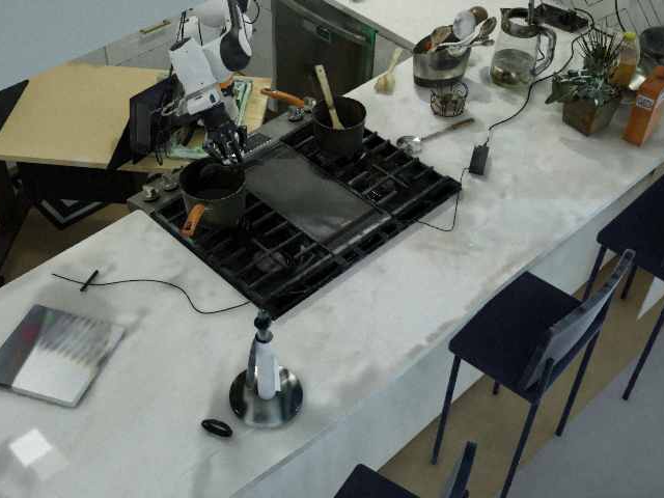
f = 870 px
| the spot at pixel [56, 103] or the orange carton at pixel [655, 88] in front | The orange carton at pixel [655, 88]. |
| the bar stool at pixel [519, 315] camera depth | 2.67 metres. |
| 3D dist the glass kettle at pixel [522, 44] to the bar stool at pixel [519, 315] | 0.94 metres. |
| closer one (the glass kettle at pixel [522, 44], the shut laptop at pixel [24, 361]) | The shut laptop. |
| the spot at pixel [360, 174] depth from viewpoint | 2.68 metres. |
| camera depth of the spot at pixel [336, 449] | 2.65 metres. |
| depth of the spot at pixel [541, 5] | 3.43 metres. |
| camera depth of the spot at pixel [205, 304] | 2.34 metres. |
